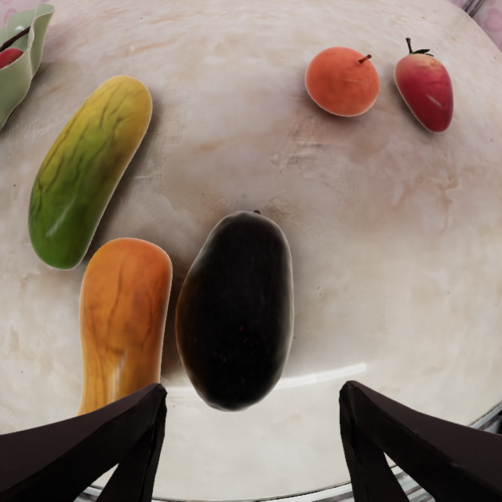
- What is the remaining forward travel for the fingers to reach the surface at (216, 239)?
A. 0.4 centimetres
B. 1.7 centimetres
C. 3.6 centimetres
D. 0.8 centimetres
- C. 3.6 centimetres
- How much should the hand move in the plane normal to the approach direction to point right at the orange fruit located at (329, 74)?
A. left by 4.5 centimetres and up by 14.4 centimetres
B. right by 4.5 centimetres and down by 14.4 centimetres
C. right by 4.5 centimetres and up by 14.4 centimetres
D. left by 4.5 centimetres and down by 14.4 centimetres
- C. right by 4.5 centimetres and up by 14.4 centimetres
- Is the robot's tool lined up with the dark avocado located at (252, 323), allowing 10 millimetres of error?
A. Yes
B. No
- B. No
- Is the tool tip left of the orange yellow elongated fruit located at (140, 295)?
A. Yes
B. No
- B. No
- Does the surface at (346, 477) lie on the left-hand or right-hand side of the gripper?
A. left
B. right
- B. right
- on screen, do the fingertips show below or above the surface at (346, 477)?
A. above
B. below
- A. above
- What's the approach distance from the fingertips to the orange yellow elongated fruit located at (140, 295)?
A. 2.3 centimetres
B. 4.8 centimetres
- A. 2.3 centimetres
